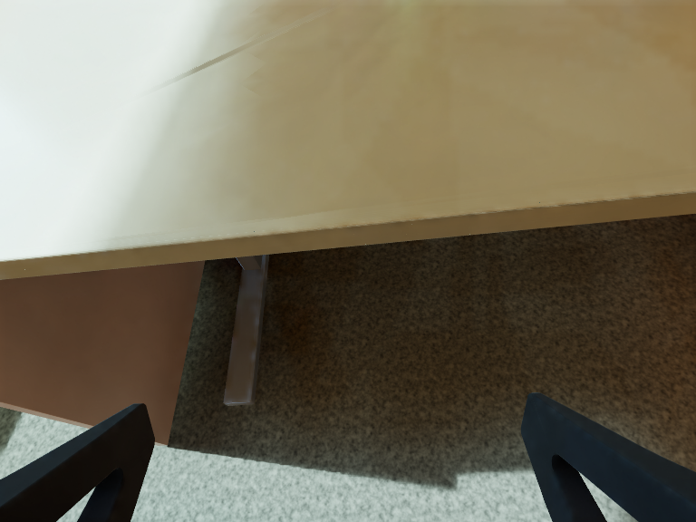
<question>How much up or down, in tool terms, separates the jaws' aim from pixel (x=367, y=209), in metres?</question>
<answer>Up: 0.013 meters</answer>
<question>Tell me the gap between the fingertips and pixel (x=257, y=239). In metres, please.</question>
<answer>0.166 meters</answer>
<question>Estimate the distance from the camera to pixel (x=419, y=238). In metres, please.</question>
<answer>0.253 meters</answer>
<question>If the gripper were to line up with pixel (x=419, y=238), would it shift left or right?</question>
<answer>Right</answer>
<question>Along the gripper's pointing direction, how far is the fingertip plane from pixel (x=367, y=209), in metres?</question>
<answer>0.158 meters</answer>
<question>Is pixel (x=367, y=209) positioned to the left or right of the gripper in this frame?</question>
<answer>Right</answer>
